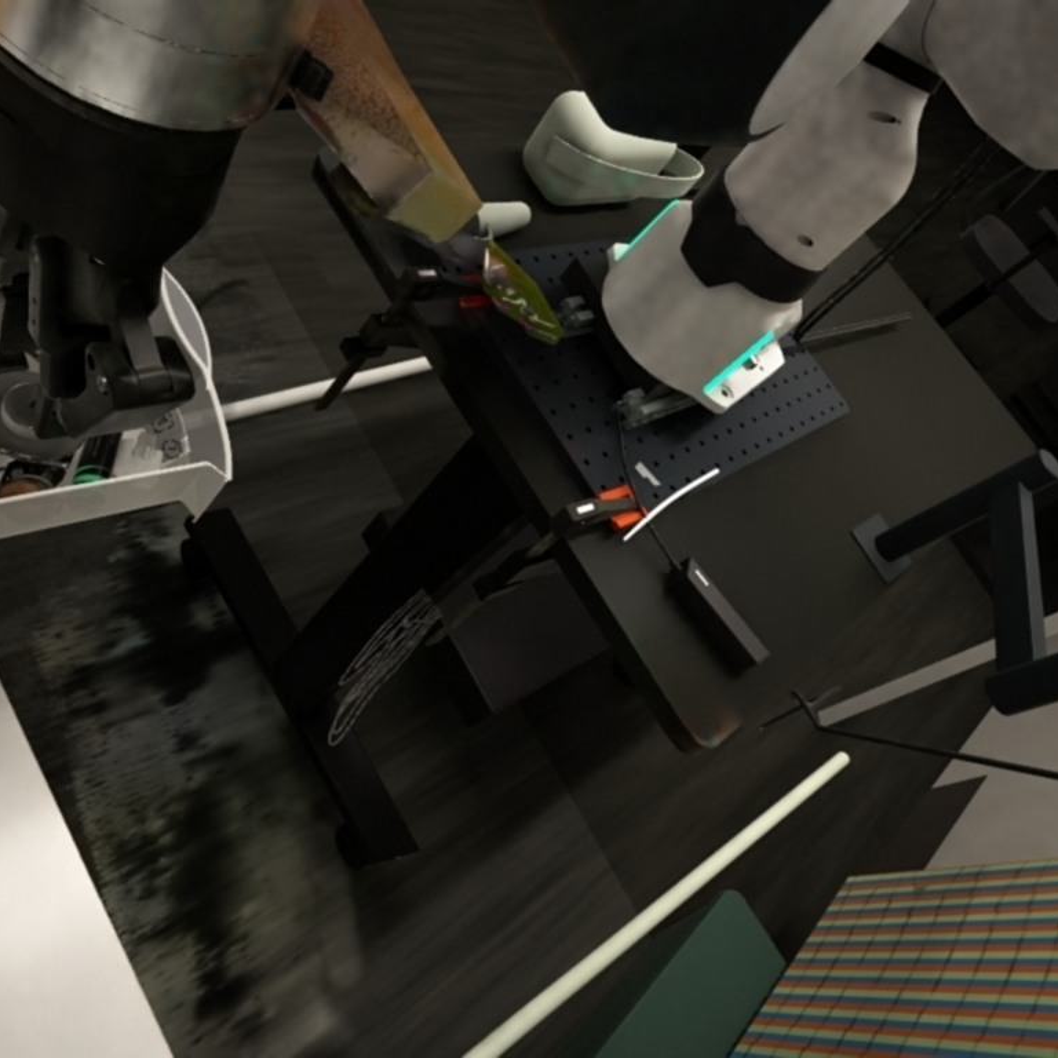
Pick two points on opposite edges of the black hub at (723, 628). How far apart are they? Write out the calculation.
Actual size ≈ 9.2 cm
Edges: (678, 573), (753, 665)
Size in the image = √((753 − 678)² + (665 − 573)²) = 119 px
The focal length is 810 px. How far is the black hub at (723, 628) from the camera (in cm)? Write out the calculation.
Distance = focal length × actual size / size in the image = 810 × 9.2 / 119 = 62.6 cm
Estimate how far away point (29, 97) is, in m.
0.20
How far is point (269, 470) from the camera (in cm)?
153.4
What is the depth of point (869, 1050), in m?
1.07
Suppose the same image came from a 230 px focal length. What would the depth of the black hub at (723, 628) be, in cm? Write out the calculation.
Distance = focal length × actual size / size in the image = 230 × 9.2 / 119 = 17.8 cm
